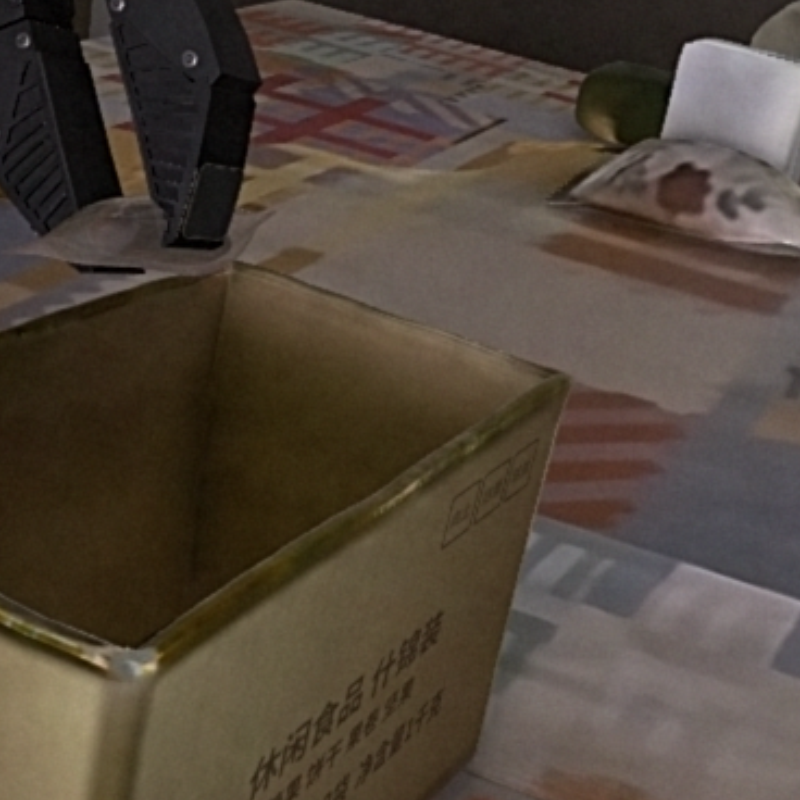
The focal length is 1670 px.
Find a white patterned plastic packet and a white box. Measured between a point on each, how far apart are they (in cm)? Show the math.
White patterned plastic packet: at (688, 177), depth: about 128.1 cm
White box: at (764, 120), depth: about 132.3 cm
Gap across the image: about 8.2 cm
Depth gap = 132.3 - 128.1 = 4.2 cm
Distance = sqrt(gap across the image^2 + depth gap^2) = sqrt(8.2^2 + 4.2^2) = 9.2 cm
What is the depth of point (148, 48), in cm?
45.8
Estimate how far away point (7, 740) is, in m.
0.38
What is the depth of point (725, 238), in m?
1.28
